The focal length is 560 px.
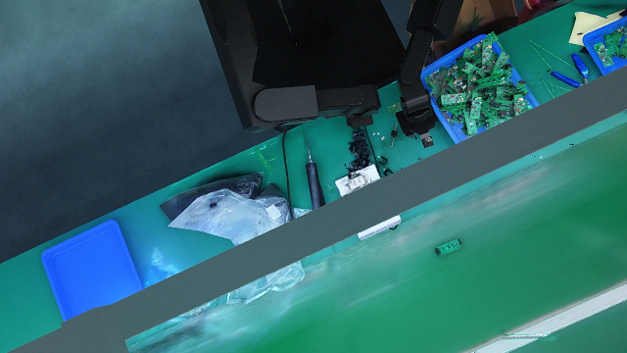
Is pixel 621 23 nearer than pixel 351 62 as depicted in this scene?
Yes

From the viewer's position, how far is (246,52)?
128.7 centimetres

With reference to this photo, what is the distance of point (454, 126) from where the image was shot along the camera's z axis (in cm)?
165.5

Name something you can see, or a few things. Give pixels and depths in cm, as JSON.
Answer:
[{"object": "dark electric screwdriver", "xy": [315, 188], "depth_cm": 164.3}, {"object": "blue tray", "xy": [609, 27], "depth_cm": 161.6}, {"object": "plastic bag", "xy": [218, 206], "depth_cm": 160.1}, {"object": "green circuit board", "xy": [488, 81], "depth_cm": 159.6}]

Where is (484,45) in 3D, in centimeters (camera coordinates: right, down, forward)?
(49.6, -37.9, 162.7)

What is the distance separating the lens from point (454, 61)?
5.498 feet

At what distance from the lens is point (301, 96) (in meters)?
1.325

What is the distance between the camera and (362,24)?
7.250 feet

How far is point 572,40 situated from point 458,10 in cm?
42.0

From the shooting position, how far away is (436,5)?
144.2 cm

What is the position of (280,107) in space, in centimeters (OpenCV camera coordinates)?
(-7.6, -16.0, 129.8)

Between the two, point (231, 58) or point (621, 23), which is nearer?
point (231, 58)

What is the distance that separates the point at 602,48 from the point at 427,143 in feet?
2.025

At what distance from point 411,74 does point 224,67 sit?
1.585ft

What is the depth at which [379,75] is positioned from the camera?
2.177m

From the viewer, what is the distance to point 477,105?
161.4 cm

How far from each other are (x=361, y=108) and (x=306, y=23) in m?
0.906

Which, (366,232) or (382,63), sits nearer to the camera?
(366,232)
